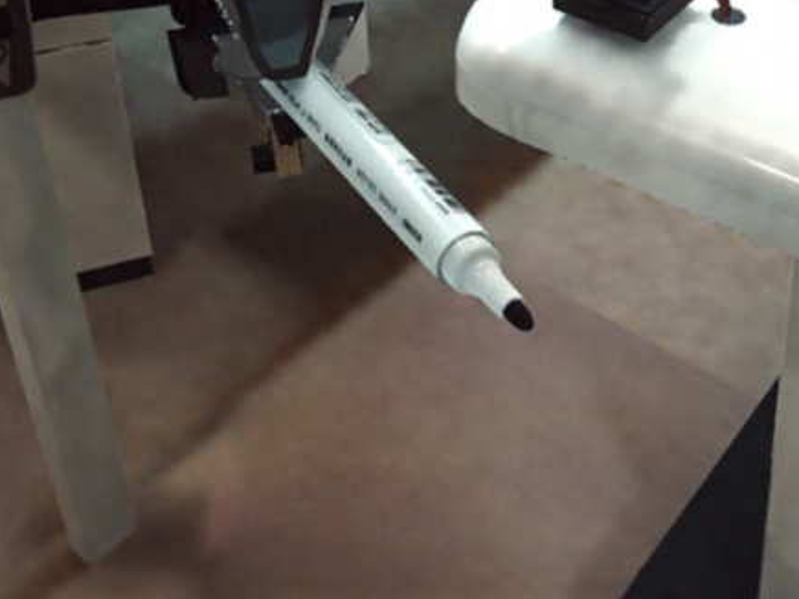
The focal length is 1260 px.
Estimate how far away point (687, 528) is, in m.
1.125
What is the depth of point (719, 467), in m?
1.180
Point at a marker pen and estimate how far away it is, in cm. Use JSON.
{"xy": [412, 203], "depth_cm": 28.5}
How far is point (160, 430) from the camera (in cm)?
135.9
